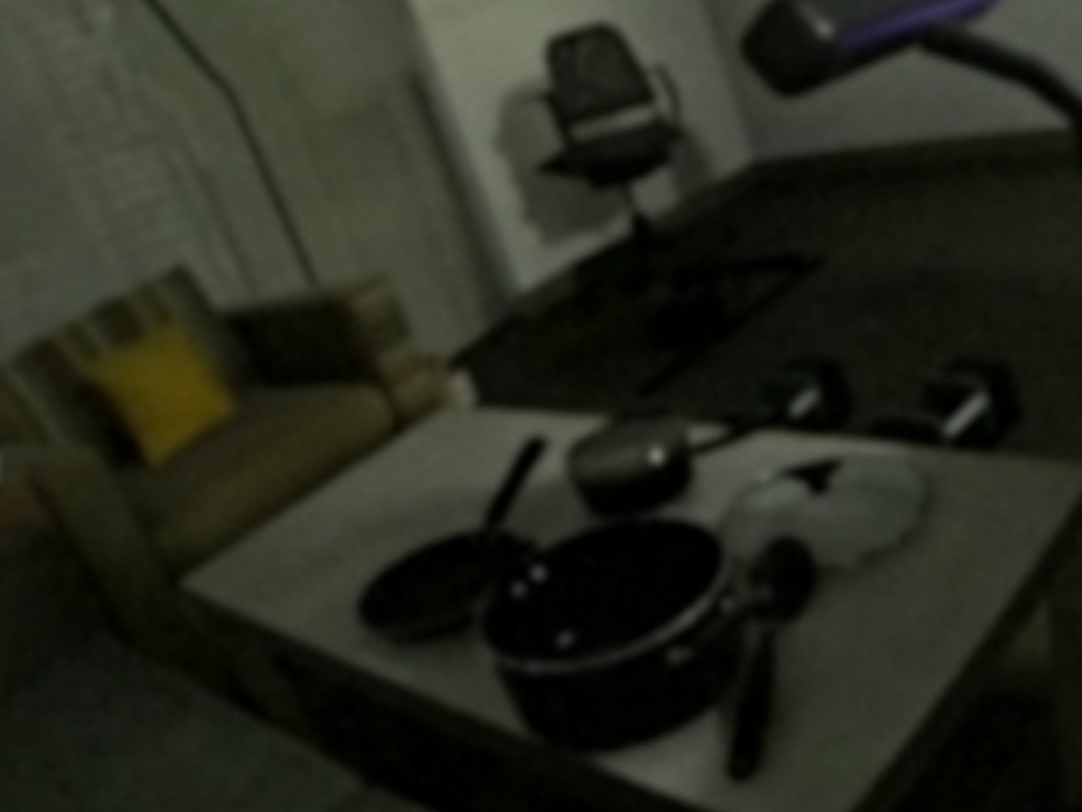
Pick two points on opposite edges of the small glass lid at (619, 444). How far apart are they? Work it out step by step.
Real span ≈ 15.2 cm
Edges: (564, 463), (685, 423)
Span in pixels = sqrt((685 - 564)^2 + (463 - 423)^2) = 127 px
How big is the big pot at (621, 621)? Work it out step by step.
Real span ≈ 21.0 cm
Edges: (493, 669), (738, 594)
Span in pixels = sqrt((738 - 493)^2 + (669 - 594)^2) = 256 px
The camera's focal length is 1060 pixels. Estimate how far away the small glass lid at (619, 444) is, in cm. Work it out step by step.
Depth = focal length * real span / span in pixels = 1060 * 15.2 / 127 = 126.9 cm
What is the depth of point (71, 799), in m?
1.17
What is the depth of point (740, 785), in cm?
78.0
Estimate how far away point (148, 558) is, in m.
1.85
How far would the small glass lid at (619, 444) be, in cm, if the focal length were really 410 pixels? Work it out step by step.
Depth = focal length * real span / span in pixels = 410 * 15.2 / 127 = 49.1 cm
